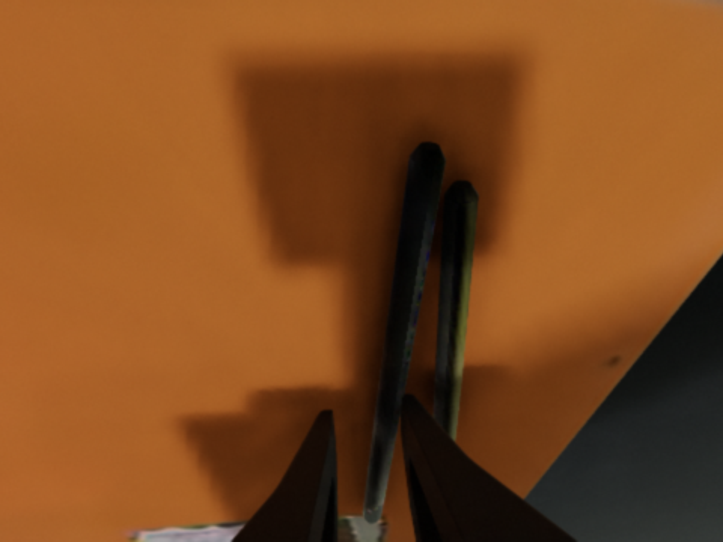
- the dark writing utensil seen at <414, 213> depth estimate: 72 mm
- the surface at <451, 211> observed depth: 73 mm
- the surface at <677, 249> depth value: 87 mm
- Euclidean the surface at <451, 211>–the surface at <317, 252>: 26 mm
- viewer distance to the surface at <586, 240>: 84 mm
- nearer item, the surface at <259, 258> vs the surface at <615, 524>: the surface at <259, 258>
